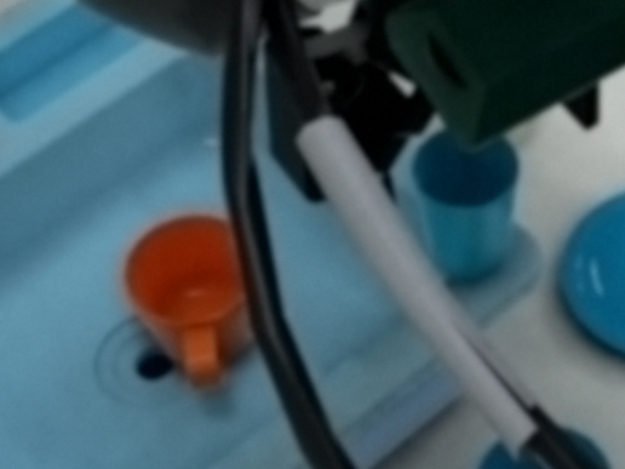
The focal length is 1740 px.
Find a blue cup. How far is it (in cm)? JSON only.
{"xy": [446, 188], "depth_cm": 69.5}
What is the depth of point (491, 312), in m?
0.693
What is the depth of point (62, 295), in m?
0.758
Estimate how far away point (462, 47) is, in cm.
46.0
